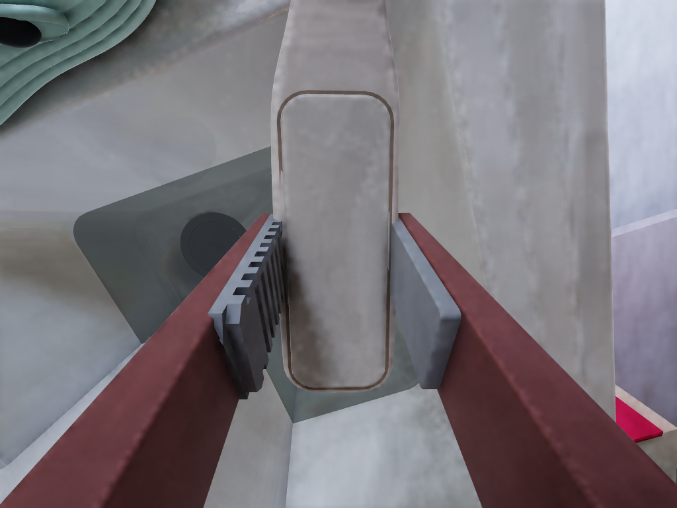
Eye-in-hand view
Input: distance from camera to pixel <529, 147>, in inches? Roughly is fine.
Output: I'd say 5 inches.
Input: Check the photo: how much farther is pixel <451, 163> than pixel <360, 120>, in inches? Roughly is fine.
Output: Around 3 inches, I think.
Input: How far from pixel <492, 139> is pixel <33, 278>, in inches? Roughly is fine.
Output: Close to 16 inches.
